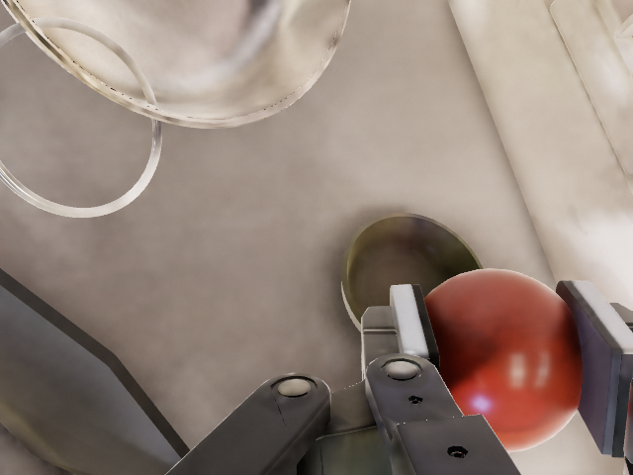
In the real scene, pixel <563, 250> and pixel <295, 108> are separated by 4 in, point to point.
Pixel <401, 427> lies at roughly 4 in from the camera.
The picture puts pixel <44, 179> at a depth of 7 in.
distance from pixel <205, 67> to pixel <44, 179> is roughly 2 in
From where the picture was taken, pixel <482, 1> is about 10 in away.
